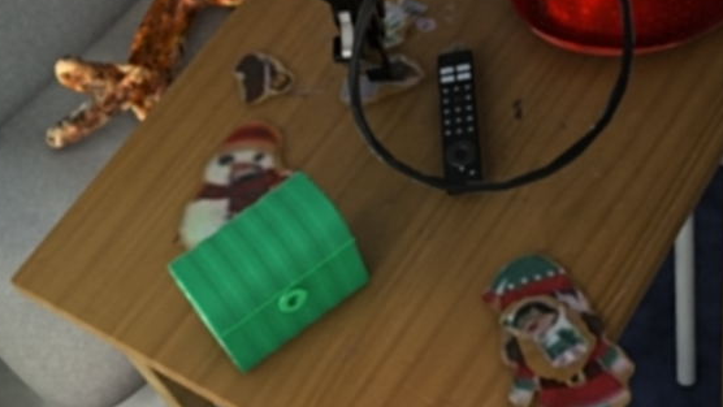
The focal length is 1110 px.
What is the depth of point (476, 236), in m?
0.883
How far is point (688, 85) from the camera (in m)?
0.903
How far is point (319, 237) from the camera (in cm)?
82.6
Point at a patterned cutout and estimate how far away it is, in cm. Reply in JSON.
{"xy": [593, 402], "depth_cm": 77.0}
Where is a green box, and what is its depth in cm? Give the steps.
Position in the image: (272, 284)
Endpoints: (204, 320), (343, 219)
Size in pixels = √((343 - 204)² + (320 - 219)²) = 172 px
Real size ≈ 12.8 cm
Depth = focal length · real size / size in pixels = 1110 · 12.8 / 172 = 82.6 cm
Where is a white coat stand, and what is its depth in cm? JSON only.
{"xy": [687, 310], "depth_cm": 168.6}
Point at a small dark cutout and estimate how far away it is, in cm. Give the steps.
Position in the image: (256, 82)
Endpoints: (238, 82), (283, 67)
Size in pixels = √((283 - 238)² + (82 - 67)²) = 47 px
Real size ≈ 4.6 cm
Depth = focal length · real size / size in pixels = 1110 · 4.6 / 47 = 108.6 cm
